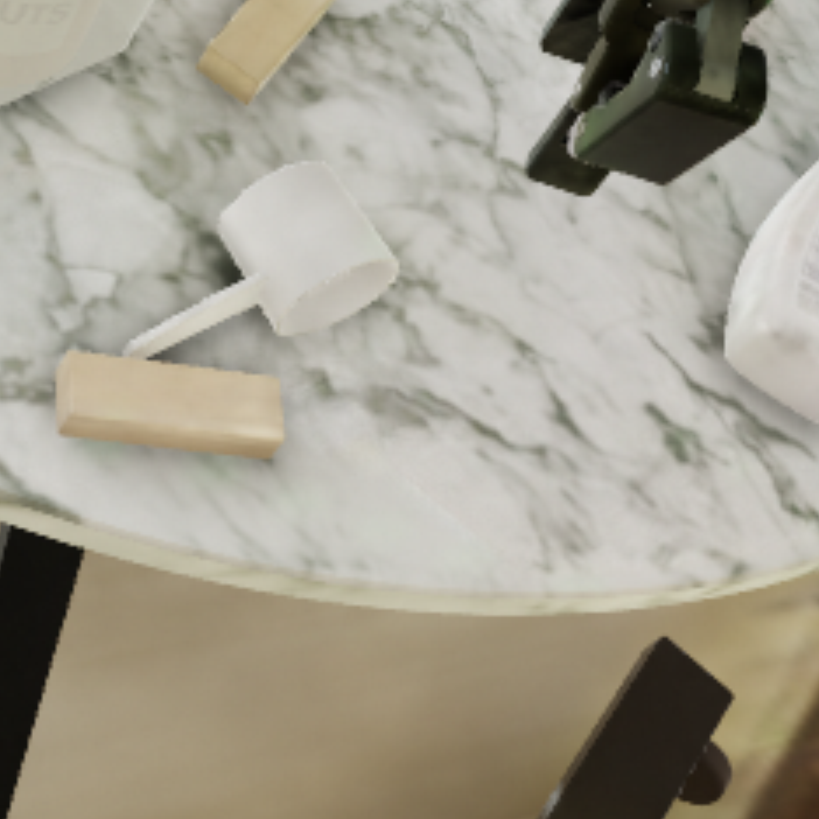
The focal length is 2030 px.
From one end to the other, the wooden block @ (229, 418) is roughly 7.7 cm.
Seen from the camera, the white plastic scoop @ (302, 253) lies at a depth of 68.9 cm.
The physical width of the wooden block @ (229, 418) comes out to 2.8 cm.
